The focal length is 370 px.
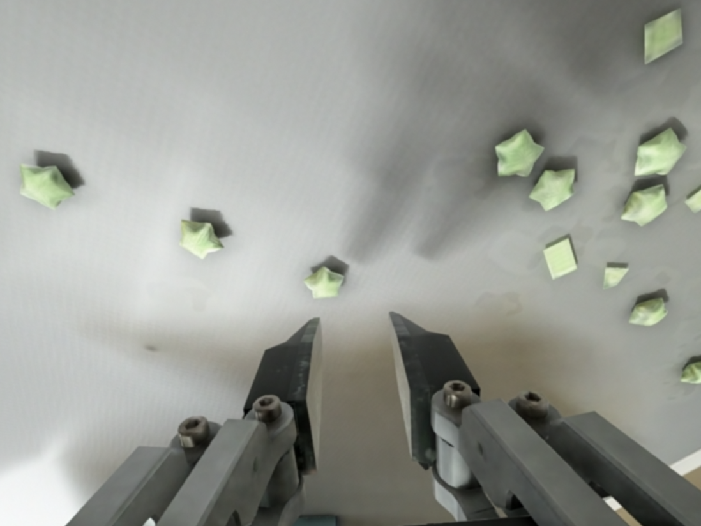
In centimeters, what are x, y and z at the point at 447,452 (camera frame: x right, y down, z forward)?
(1.9, 3.7, 6.9)

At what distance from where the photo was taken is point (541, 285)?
0.528ft

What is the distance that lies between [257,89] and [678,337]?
0.225 meters

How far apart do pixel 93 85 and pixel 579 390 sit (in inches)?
10.19

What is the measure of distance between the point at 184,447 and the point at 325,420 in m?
0.160

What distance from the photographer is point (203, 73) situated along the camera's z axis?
11.1cm

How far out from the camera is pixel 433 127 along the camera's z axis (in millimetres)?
122

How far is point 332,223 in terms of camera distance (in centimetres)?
14.0

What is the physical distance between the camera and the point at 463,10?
0.105m

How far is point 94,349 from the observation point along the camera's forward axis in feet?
0.566

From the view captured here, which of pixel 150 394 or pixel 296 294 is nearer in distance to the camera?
pixel 296 294

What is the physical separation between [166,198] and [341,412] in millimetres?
146

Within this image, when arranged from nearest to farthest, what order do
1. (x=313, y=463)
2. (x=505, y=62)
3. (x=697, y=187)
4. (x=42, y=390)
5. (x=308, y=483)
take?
(x=313, y=463)
(x=505, y=62)
(x=697, y=187)
(x=42, y=390)
(x=308, y=483)

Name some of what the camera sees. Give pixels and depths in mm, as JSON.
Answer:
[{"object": "paper star", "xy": [698, 376], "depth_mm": 188}, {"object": "paper offcut", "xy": [658, 35], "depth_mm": 108}]

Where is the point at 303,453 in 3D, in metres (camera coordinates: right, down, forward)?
(-0.011, 0.043, 0.081)

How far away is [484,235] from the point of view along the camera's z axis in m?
0.146

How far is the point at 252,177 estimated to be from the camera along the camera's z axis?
0.129 metres

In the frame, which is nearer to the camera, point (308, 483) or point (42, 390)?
point (42, 390)
